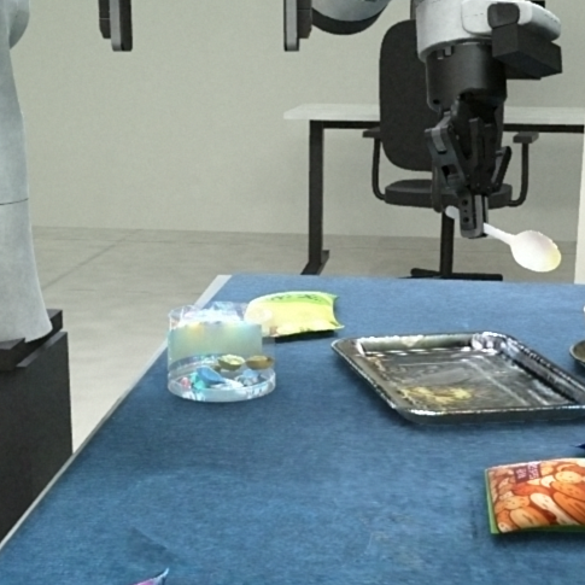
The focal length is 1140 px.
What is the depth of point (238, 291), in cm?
146.4
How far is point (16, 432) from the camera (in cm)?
114.5
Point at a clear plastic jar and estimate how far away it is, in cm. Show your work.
Pixel: (240, 360)
Opposite edges: (167, 345), (274, 345)
Apparent span = 274 − 167 = 107 px
Physical span ≈ 9.7 cm
Distance from the camera = focal length × physical span ÷ apparent span = 1140 × 9.7 ÷ 107 = 103.3 cm
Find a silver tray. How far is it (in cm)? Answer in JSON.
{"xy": [461, 380], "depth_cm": 108.5}
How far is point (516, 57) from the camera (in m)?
1.010
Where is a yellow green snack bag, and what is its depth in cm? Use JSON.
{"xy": [308, 305], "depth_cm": 125.9}
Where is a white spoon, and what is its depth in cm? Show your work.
Pixel: (545, 256)
Opposite edges: (516, 259), (525, 231)
Apparent span = √((525 − 516)² + (259 − 231)²) = 29 px
Physical span ≈ 2.7 cm
Distance from the camera = focal length × physical span ÷ apparent span = 1140 × 2.7 ÷ 29 = 106.1 cm
